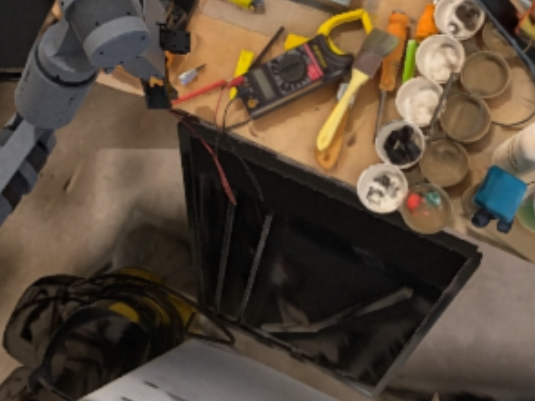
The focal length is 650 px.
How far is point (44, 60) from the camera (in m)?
0.651
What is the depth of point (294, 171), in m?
1.179
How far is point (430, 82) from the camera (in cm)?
98.9
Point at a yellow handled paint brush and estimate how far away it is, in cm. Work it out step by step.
Pixel: (385, 42)
Edge pixels: (319, 132), (388, 31)
Size in pixels = sqrt((388 - 319)**2 + (132 - 31)**2) = 122 px
Actual size ~ 19.0 cm
Depth = focal length * actual size / size in pixels = 650 * 19.0 / 122 = 101.2 cm
